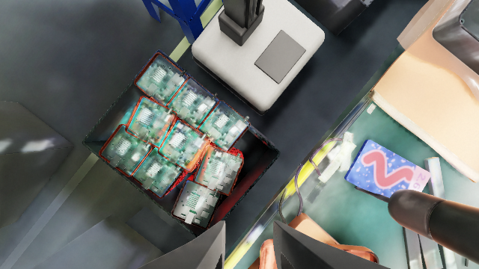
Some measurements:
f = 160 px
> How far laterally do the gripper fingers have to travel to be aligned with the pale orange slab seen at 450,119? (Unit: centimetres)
Estimate: 24.7cm to the right.
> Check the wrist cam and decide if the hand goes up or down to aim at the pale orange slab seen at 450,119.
That's a move up.
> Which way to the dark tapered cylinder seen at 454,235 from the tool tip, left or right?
Right, I think.
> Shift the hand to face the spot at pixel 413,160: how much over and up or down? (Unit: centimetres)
20.8cm to the right and 1.5cm up, roughly.
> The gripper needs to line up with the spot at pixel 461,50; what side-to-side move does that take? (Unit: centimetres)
For the spot at pixel 461,50: 24.1cm to the right.
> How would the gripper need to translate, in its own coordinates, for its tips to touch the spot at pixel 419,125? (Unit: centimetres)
Estimate: 21.0cm to the right, 5.7cm up and 10.9cm forward.
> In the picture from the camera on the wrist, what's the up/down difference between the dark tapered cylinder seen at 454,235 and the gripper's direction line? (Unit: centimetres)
Should be 1.5cm down.
